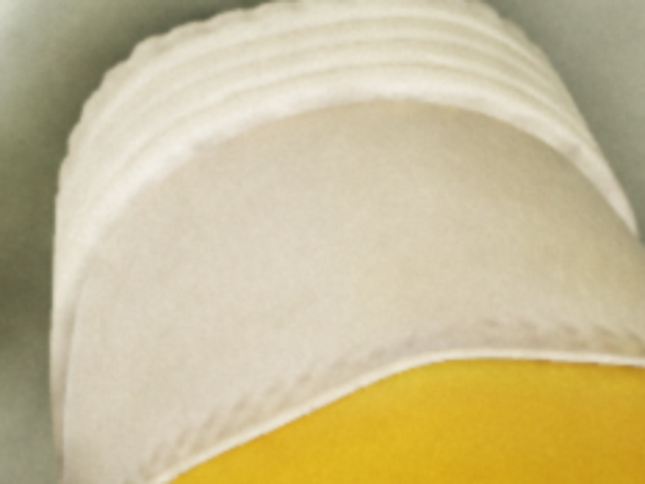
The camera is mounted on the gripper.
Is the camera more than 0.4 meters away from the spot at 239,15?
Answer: No.
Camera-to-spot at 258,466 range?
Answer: 0.125 meters.
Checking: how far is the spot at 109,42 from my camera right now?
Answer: 0.164 meters.
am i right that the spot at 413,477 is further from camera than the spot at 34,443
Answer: No.
